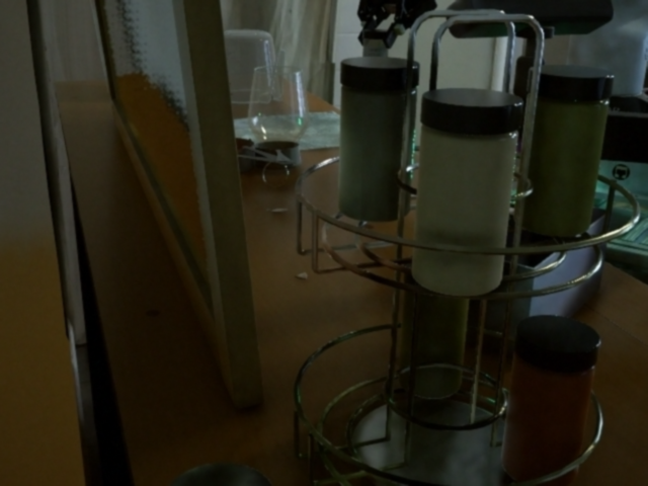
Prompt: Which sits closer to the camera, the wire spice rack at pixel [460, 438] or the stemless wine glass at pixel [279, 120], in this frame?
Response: the wire spice rack

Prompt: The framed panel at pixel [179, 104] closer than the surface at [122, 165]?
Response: yes

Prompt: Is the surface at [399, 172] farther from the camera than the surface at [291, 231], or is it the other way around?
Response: the surface at [291, 231]

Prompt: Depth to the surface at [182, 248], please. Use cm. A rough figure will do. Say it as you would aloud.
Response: sixty-six centimetres

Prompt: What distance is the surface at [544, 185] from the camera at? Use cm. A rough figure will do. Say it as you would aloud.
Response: forty-two centimetres

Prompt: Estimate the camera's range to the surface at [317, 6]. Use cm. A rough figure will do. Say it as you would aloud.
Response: two hundred twenty-six centimetres

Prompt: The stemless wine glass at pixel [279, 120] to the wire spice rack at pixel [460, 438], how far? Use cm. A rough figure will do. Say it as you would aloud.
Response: sixty-nine centimetres

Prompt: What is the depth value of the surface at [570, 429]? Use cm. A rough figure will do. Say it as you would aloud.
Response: forty-two centimetres

